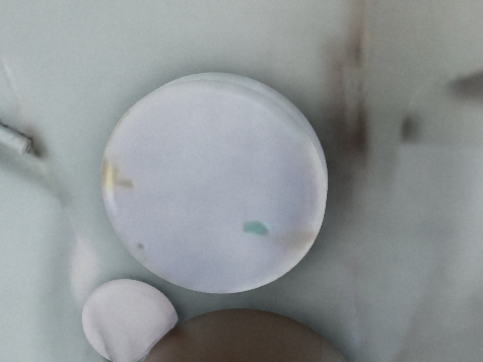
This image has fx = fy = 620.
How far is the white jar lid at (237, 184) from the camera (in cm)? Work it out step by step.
Physical size ≈ 6.8 cm
Edges: (101, 168), (326, 196)
Apparent size = √((326 − 101)² + (196 − 168)²) = 227 px
Depth = focal length × physical size / apparent size = 620 × 6.8 / 227 = 18.6 cm
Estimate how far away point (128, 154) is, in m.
0.18
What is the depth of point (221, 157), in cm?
18.1
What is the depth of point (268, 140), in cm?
17.8
